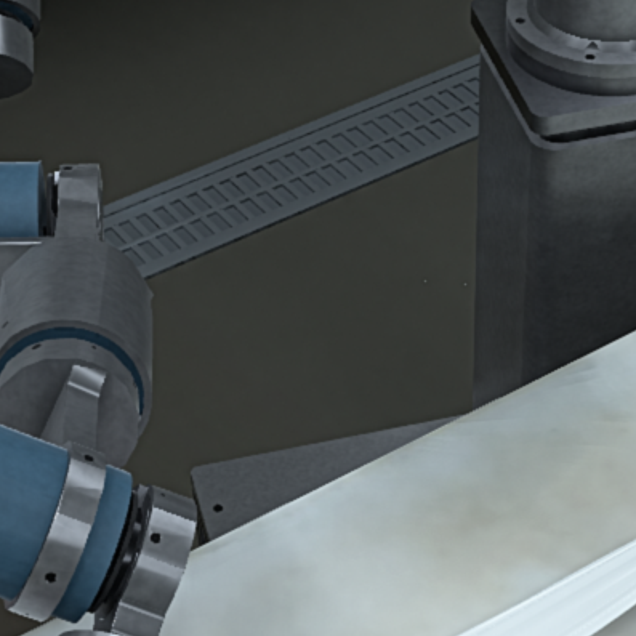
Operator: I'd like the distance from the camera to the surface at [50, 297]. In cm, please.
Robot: Around 85 cm.
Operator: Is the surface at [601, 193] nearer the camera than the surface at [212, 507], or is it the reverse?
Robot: The surface at [601, 193].
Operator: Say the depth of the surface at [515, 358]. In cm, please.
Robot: Around 145 cm.
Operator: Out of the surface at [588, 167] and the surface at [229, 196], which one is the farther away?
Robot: The surface at [229, 196].
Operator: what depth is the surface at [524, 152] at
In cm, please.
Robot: Around 133 cm.
